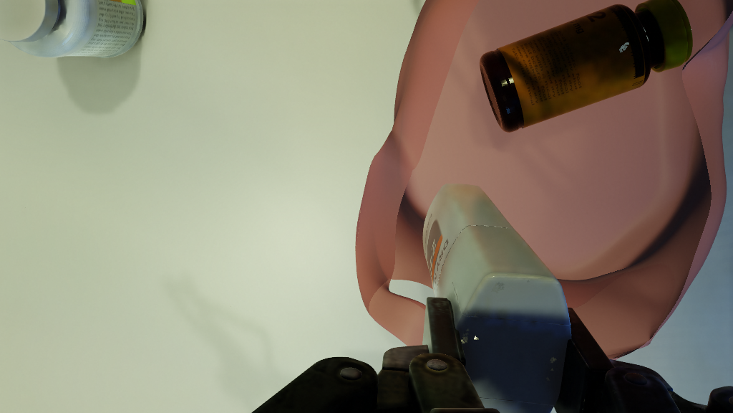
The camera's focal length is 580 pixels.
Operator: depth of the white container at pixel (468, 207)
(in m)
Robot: 0.206
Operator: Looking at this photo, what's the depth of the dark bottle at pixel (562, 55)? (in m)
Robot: 0.312
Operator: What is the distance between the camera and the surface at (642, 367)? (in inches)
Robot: 5.4
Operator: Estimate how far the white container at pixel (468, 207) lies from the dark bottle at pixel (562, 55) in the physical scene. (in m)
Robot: 0.151
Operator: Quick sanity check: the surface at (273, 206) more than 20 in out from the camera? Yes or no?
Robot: no
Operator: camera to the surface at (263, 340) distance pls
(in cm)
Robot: 42.4
